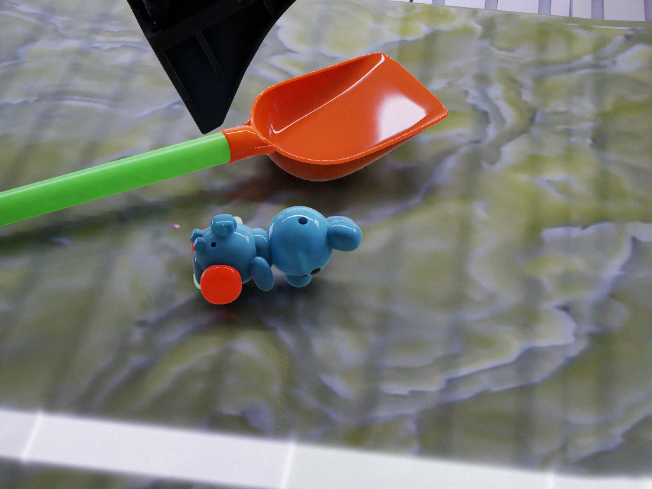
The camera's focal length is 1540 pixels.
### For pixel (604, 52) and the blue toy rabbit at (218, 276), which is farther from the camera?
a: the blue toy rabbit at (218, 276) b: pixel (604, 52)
b: pixel (604, 52)

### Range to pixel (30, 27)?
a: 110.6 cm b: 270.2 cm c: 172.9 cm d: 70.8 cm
a: 110.6 cm

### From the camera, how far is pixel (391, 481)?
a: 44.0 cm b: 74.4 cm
b: 74.4 cm

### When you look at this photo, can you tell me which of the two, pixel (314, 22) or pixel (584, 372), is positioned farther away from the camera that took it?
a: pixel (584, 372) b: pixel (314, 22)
b: pixel (314, 22)

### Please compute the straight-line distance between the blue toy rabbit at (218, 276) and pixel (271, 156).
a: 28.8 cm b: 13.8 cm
b: 13.8 cm

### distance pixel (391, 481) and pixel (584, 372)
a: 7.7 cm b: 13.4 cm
b: 13.4 cm

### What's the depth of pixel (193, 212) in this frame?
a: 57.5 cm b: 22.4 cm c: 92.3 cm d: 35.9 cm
c: 92.3 cm

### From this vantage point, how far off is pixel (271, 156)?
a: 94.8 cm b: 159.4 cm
a: 94.8 cm

